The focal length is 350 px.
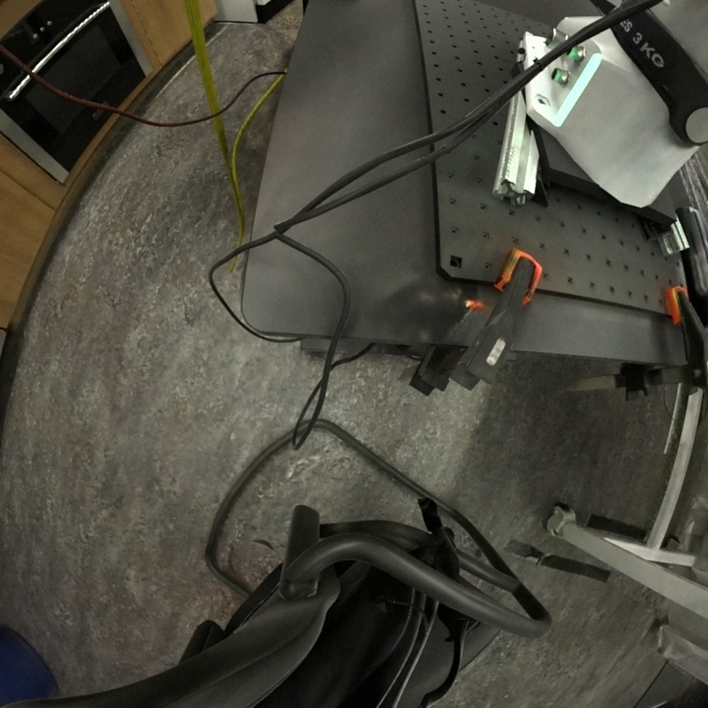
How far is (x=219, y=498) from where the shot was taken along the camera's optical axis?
0.912 metres

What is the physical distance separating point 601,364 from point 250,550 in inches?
51.99

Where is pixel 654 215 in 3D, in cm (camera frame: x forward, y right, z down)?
(22.7, 28.5, -13.2)

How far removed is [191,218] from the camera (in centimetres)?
100.8

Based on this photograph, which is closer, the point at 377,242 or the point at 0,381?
the point at 377,242

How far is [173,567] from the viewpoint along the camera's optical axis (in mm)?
869

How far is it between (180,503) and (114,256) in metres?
0.845

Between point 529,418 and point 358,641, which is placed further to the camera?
point 529,418

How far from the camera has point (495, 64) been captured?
27.1 cm

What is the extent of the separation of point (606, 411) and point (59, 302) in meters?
2.010

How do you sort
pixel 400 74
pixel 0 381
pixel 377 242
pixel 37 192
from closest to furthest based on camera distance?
pixel 377 242 → pixel 400 74 → pixel 37 192 → pixel 0 381

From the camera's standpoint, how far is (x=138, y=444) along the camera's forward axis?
2.994 feet

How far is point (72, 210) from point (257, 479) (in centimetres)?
125.3

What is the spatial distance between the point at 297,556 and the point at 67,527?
115.2 centimetres

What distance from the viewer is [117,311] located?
0.956 meters

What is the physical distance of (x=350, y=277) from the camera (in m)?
0.240

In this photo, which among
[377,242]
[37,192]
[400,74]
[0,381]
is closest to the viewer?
[377,242]

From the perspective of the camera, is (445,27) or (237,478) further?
(237,478)

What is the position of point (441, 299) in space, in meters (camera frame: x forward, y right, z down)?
(0.244, 0.062, -0.039)

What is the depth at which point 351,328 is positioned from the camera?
236 millimetres

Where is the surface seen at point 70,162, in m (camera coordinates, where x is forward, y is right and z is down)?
(0.815, -0.997, -0.683)

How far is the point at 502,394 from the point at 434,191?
88.5cm

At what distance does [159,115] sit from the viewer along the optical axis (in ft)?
3.467
